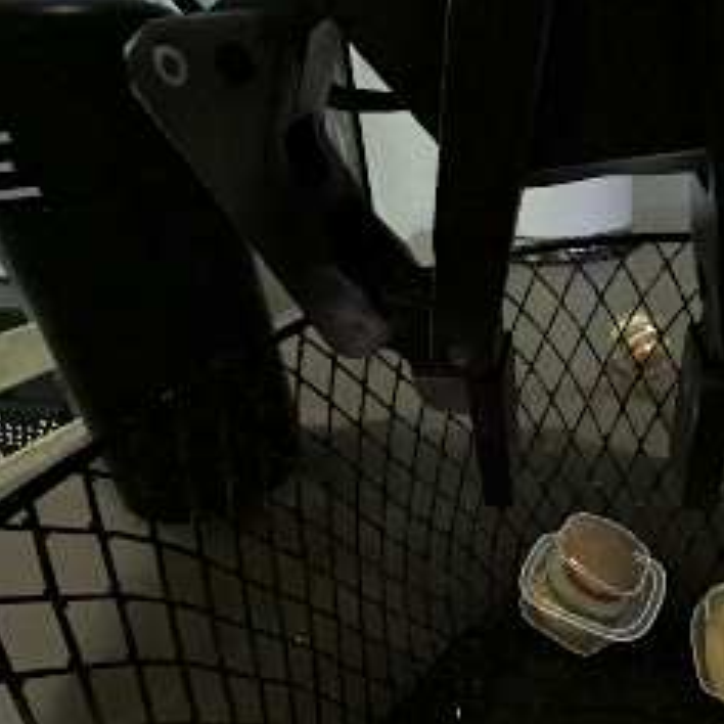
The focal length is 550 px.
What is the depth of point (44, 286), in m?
0.194
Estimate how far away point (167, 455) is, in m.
0.224
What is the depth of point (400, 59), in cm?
7.4
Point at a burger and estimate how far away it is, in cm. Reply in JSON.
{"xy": [602, 578], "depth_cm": 14.6}
